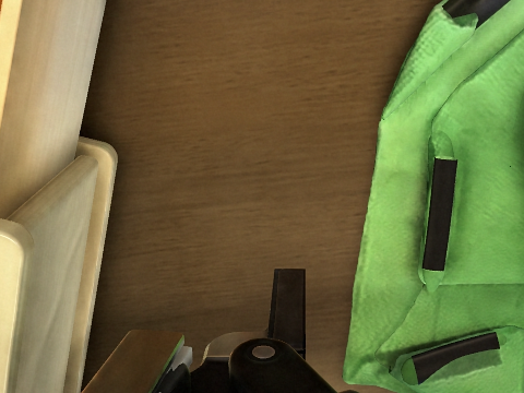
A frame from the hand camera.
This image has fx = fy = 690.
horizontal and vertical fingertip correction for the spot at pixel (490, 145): 46 mm to the right and 9 mm up
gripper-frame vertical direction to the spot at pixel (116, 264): Down
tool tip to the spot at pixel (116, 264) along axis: 137 mm
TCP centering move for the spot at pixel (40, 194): 125 mm to the left and 2 mm up
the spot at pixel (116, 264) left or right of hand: Left
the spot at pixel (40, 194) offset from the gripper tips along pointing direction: 74 mm
